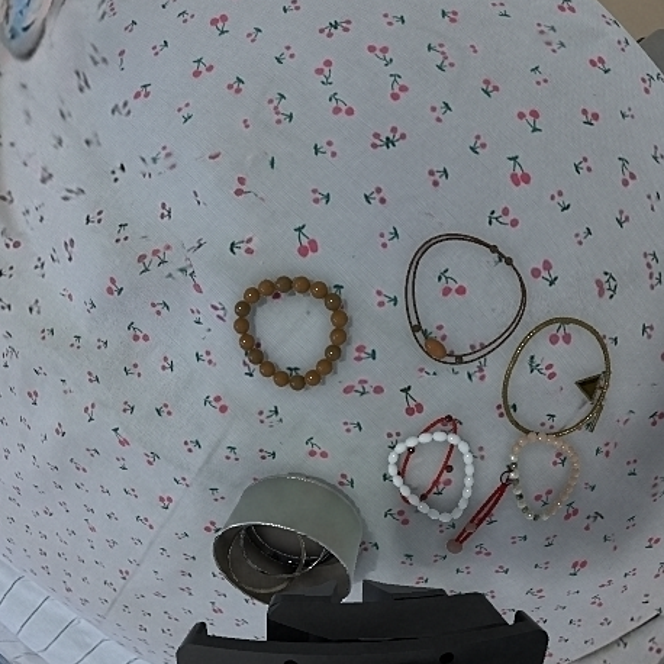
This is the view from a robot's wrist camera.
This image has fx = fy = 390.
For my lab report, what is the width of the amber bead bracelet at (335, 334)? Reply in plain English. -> Approximately 3 inches.
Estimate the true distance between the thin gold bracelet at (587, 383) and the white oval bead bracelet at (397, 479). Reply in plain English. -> approx 5 inches
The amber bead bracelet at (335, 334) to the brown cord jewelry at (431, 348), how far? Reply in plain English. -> Best guess: 2 inches.
